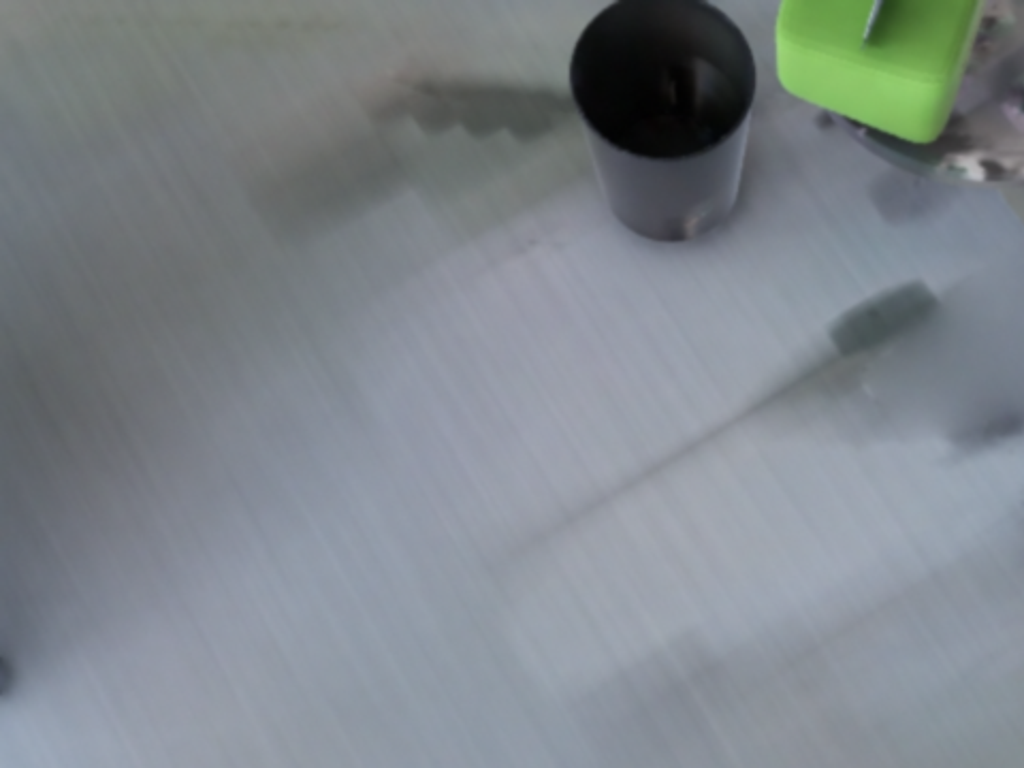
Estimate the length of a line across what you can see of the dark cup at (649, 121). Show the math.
Physical size ≈ 7.8 cm
Edge pixels: (580, 121), (748, 121)
Apparent size = 748 - 580 = 168 px
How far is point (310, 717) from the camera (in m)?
0.830
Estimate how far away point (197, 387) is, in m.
0.881
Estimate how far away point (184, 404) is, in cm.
87.8
